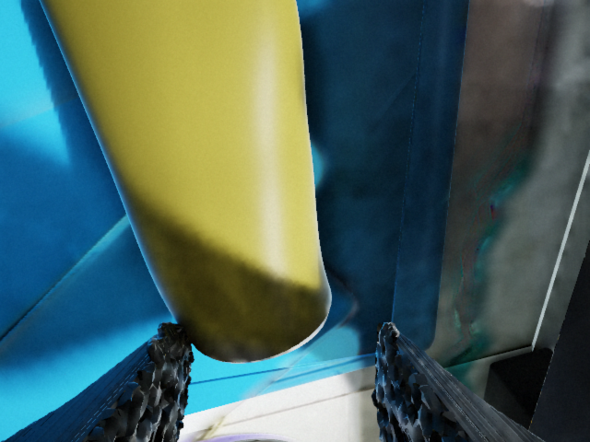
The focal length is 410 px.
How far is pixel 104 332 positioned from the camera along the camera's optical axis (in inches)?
4.69

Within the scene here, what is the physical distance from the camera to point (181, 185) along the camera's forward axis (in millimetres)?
79

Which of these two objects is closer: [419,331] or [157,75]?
[157,75]

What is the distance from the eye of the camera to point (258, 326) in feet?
0.291

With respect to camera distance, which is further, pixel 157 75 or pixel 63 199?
pixel 63 199

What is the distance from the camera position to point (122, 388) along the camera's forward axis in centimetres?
6.5

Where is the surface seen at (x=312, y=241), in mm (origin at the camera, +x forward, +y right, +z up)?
(94, 4, -5)

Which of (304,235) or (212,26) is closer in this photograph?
(212,26)

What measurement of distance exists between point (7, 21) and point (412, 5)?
0.082 meters

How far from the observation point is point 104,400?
6.1 cm

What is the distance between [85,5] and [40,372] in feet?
0.340

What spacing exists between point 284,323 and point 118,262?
4.9 centimetres

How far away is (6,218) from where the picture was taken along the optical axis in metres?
0.096

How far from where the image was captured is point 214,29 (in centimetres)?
6.9

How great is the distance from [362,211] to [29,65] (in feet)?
0.278

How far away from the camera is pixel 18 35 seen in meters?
0.079

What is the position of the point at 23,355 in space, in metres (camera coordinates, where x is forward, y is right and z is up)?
(0.117, -0.076, -0.038)
